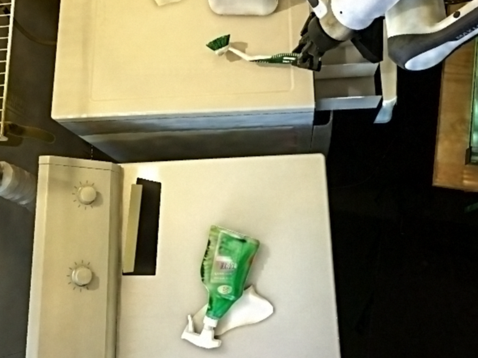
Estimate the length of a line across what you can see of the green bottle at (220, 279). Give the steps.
Real span ≈ 26.2 cm
Edge pixels: (198, 345), (236, 232)
Apparent span = √((236 − 198)² + (345 − 232)²) = 119 px
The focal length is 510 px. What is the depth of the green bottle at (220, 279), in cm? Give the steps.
Distance from the camera = focal length × real span ÷ apparent span = 510 × 26.2 ÷ 119 = 112.3 cm
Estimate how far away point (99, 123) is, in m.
1.312
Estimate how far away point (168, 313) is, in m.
1.192
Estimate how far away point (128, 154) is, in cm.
165.4
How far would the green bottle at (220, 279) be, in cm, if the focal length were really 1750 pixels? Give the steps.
Distance from the camera = focal length × real span ÷ apparent span = 1750 × 26.2 ÷ 119 = 385.3 cm
